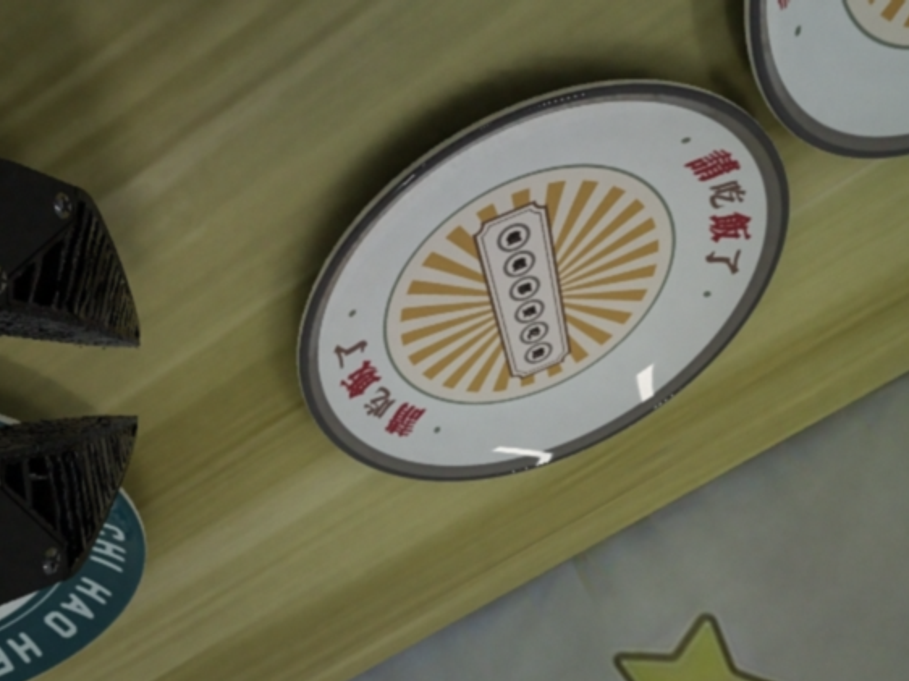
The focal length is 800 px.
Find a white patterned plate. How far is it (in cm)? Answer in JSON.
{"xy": [646, 209], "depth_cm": 27.3}
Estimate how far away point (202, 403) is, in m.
0.278
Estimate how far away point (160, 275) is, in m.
0.234
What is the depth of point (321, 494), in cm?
34.0
